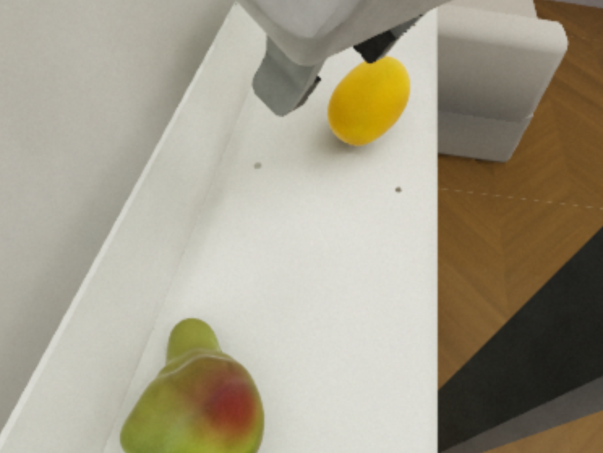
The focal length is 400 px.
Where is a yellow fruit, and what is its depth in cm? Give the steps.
Position in the image: (363, 101)
Opposite edges: (345, 75), (393, 124)
Size in pixels = sqrt((393 - 345)**2 + (124 - 75)**2) = 69 px
Actual size ~ 5.8 cm
Depth = focal length * actual size / size in pixels = 400 * 5.8 / 69 = 33.6 cm
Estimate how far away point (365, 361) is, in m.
0.269
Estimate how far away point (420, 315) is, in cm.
29.0
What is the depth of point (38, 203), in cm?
24.1
